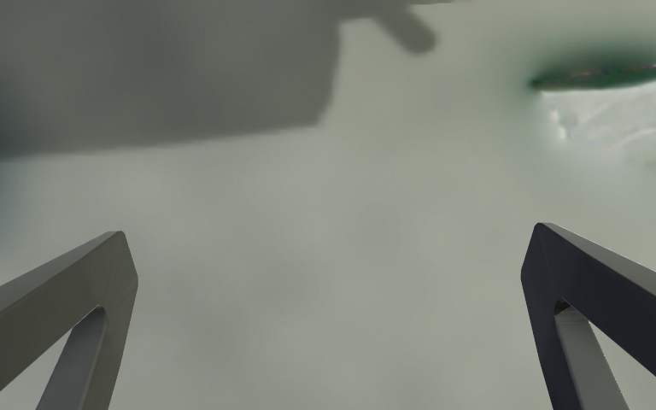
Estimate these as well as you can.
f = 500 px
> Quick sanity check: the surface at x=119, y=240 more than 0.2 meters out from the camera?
no
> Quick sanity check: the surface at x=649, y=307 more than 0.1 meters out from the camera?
no
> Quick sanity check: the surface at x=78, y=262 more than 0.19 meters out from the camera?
no
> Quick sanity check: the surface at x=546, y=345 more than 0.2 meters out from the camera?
no
